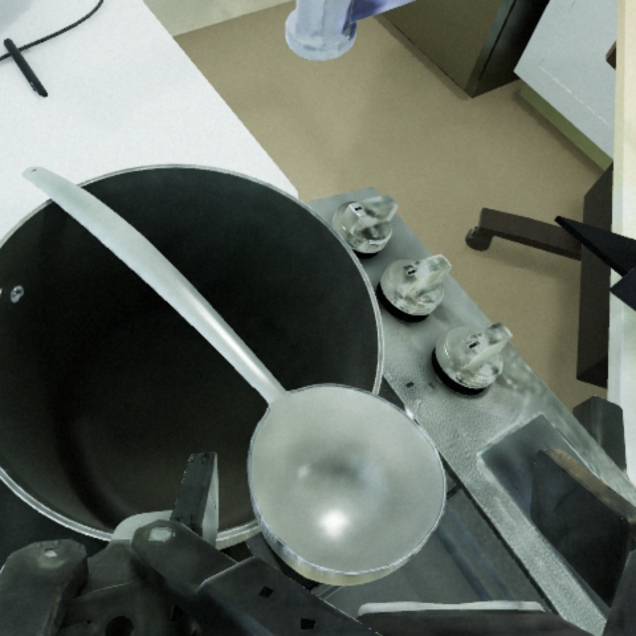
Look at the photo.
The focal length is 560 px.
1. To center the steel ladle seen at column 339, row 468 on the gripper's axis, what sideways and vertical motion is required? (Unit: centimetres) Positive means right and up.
(0.1, -2.7)
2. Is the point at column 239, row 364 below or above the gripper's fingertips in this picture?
Above.
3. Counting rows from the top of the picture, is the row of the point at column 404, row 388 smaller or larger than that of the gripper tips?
Smaller.
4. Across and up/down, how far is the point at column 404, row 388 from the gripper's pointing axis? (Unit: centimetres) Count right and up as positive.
(7.6, -5.4)
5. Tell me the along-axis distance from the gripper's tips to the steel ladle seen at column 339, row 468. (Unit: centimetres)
5.4
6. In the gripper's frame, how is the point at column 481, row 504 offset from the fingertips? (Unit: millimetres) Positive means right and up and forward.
(117, -117, 185)
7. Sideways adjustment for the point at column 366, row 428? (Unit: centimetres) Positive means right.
1.0
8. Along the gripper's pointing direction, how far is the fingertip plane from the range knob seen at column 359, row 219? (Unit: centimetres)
30.5
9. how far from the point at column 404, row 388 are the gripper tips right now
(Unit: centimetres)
25.5
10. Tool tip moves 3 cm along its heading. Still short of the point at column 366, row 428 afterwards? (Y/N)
Y.
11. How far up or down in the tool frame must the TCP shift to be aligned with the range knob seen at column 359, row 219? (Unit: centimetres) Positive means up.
6.7
